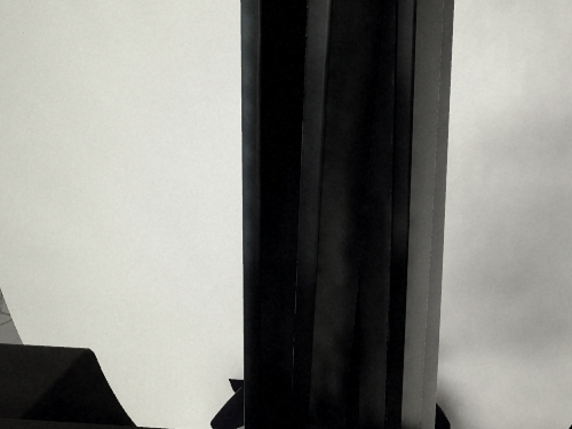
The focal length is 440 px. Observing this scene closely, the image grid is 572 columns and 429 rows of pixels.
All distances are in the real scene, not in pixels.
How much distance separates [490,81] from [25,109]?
1.638 ft

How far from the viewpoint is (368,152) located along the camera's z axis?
95 mm

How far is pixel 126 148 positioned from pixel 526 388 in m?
0.43

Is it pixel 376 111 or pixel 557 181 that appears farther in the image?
pixel 557 181

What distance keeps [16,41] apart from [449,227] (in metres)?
0.49

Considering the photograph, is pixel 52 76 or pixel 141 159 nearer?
pixel 141 159

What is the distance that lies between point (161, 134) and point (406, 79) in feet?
1.24

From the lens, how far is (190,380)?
526 millimetres

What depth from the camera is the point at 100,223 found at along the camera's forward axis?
52.8cm

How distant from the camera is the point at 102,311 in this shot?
57.8cm

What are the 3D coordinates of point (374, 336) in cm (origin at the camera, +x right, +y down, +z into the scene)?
(2.7, 3.6, 12.6)

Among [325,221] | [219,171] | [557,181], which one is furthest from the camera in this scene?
[219,171]

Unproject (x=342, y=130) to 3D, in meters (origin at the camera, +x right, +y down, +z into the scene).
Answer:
(0.011, -0.015, 0.081)

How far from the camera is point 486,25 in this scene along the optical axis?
0.864ft

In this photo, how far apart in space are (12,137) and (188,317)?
0.30 m

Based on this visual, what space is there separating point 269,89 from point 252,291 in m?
0.04

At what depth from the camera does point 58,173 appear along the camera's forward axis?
54.1cm

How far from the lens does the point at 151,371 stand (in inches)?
22.08

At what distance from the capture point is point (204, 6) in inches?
14.66

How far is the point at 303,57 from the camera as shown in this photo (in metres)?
0.09

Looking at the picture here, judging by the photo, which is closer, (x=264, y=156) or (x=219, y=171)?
(x=264, y=156)

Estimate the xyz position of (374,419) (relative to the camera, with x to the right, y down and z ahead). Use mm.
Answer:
(29, 66, 136)

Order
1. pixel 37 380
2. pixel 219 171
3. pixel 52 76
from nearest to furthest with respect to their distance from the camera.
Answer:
pixel 37 380
pixel 219 171
pixel 52 76
